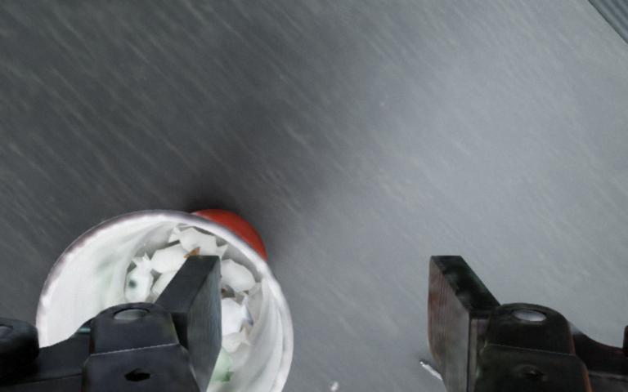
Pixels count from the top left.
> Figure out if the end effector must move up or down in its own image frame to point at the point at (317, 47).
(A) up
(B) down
(A)
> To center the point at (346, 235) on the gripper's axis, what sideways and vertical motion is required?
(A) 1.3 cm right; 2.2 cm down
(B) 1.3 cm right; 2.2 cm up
(A)
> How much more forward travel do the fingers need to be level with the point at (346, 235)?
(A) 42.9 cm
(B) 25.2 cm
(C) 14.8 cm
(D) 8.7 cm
(C)
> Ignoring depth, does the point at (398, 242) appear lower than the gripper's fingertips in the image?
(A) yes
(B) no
(B)
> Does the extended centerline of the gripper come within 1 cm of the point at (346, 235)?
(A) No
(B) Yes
(A)
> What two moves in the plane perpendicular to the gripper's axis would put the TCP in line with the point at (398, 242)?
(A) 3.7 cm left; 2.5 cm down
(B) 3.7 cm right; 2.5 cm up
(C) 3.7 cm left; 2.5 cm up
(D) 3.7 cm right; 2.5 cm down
(D)
